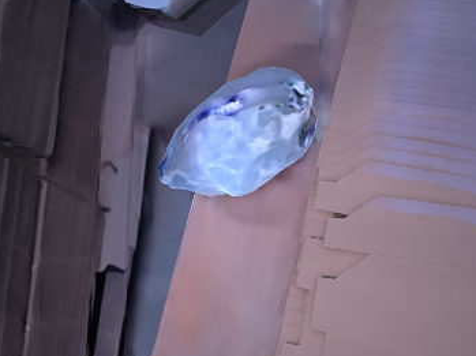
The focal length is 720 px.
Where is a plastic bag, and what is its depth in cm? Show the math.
Location: (255, 137)
Opposite edges: (178, 188), (307, 84)
Size in the image = sqrt((307 - 178)^2 + (188 - 84)^2) = 166 px
True size: about 29.9 cm
Distance from the camera = focal length * true size / size in the image = 720 * 29.9 / 166 = 129.7 cm
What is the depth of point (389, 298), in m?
1.104
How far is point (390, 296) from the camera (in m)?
1.103
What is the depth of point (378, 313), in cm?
110.2
